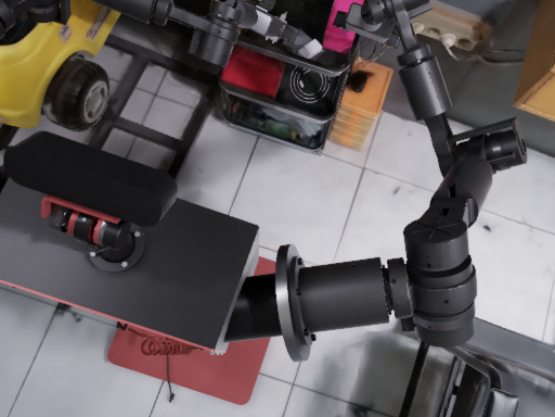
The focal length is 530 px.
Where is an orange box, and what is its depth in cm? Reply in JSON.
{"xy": [358, 105], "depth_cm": 170.6}
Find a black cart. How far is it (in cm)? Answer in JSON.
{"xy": [285, 110], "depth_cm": 161.2}
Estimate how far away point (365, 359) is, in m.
1.80
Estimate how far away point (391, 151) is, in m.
2.00
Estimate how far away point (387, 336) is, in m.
1.83
